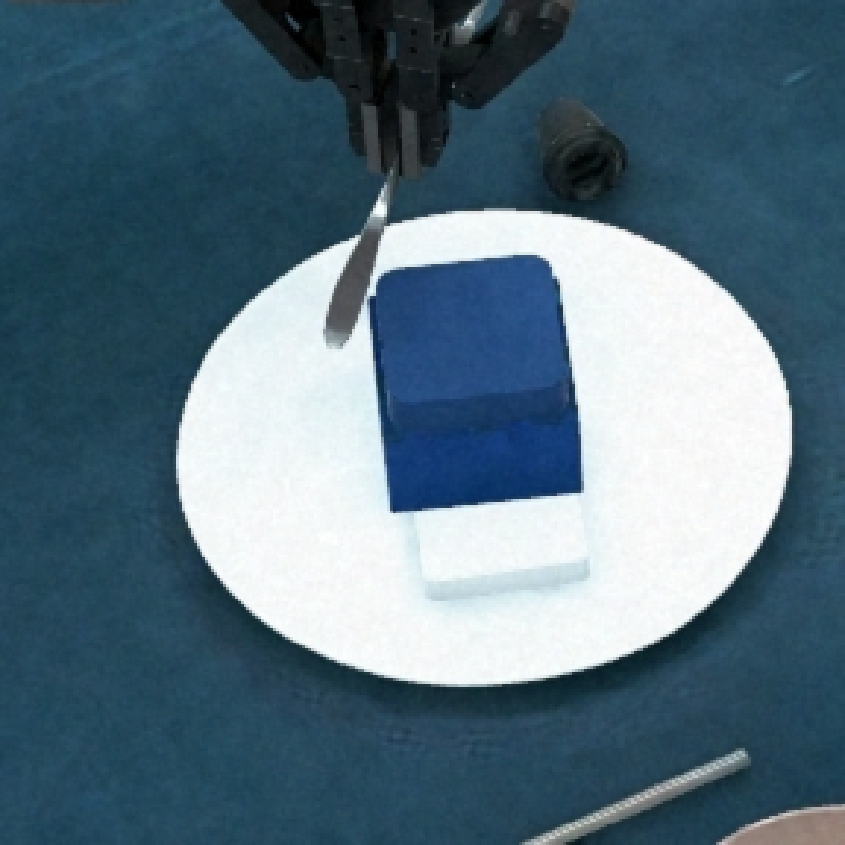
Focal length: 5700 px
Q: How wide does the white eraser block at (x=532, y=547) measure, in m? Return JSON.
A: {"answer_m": 0.03}
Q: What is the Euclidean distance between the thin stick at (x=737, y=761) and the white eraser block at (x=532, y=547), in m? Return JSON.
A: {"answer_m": 0.11}
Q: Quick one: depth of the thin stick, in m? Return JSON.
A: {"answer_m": 1.85}
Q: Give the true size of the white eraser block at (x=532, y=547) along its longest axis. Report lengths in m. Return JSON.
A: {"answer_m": 0.06}
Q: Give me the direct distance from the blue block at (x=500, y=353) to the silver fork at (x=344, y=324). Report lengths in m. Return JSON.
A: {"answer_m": 0.05}
